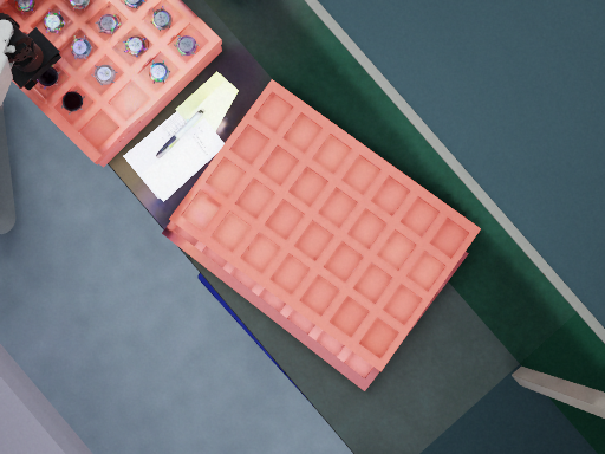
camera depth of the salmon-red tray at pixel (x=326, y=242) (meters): 1.76
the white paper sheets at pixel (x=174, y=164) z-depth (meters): 1.80
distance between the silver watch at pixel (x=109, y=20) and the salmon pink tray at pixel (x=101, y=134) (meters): 0.24
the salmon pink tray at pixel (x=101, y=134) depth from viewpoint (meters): 1.73
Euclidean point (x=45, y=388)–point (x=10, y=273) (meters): 0.36
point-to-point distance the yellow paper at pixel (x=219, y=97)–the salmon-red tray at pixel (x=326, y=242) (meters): 0.40
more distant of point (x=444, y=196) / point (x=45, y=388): point (x=45, y=388)
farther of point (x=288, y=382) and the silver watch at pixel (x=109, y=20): point (x=288, y=382)
